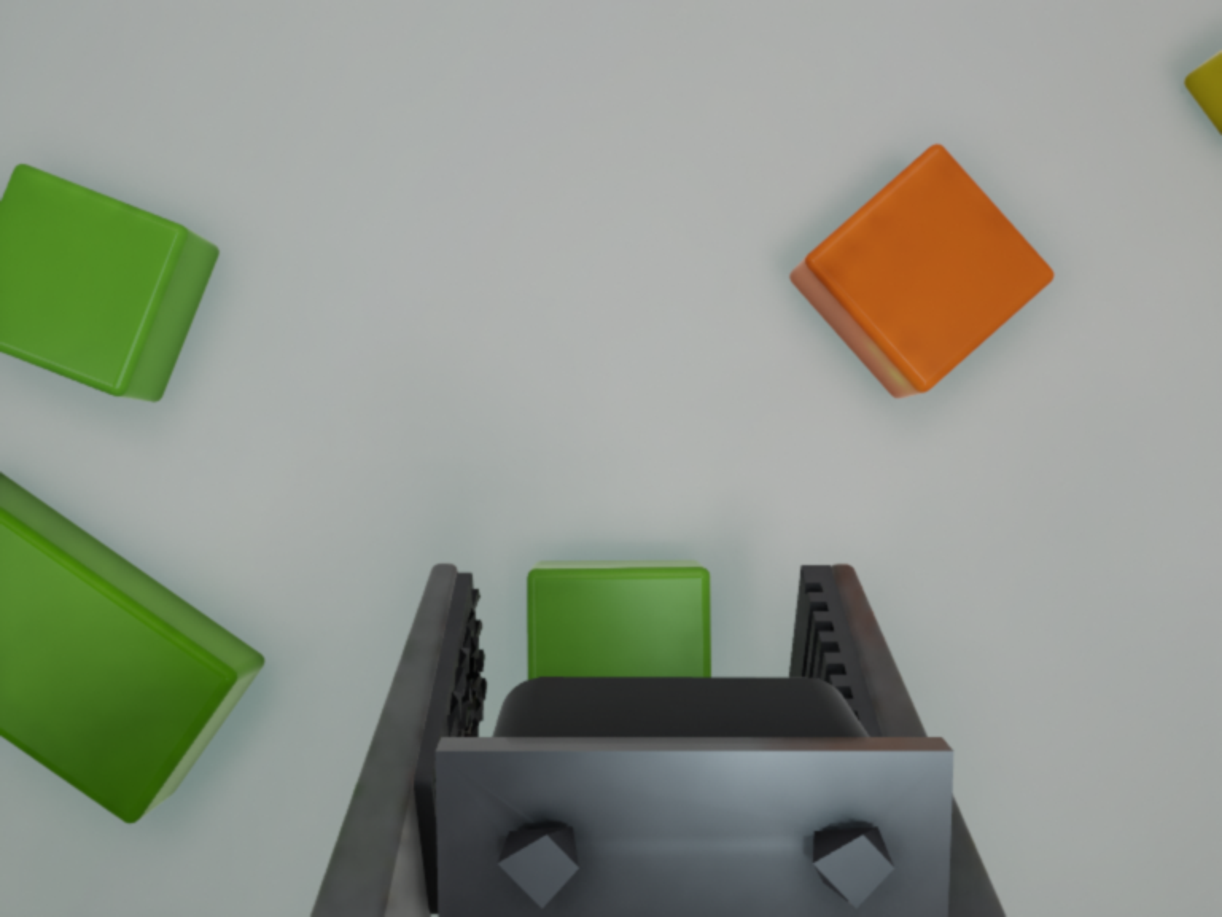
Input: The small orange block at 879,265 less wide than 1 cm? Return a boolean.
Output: False
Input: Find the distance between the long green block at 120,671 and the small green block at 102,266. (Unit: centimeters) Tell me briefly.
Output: I get 6.3 cm.
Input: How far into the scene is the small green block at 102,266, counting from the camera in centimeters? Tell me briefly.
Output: It's about 16.5 cm away.
